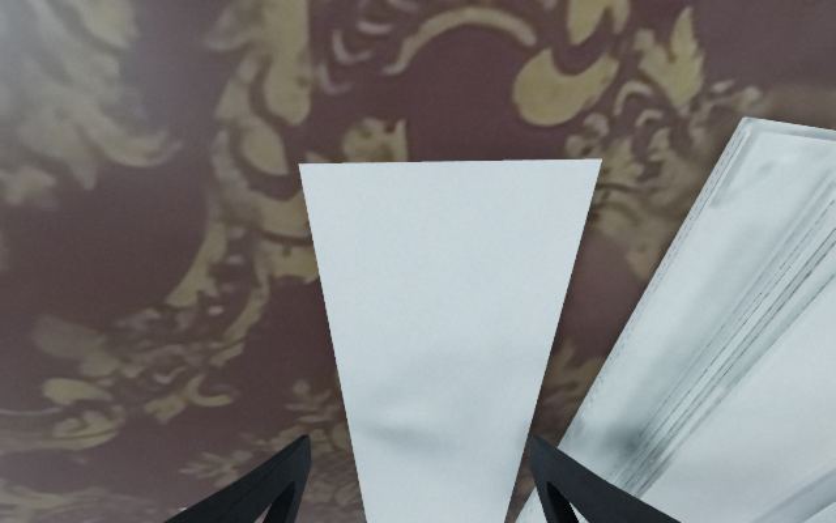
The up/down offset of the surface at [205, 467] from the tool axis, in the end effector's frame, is 32 millimeters down.
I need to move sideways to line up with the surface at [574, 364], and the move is 67 millimeters to the right.
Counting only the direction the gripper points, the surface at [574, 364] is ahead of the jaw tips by 13 millimeters.
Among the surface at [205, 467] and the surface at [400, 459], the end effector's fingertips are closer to the surface at [400, 459].
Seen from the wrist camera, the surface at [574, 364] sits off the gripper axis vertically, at 30 millimeters up.
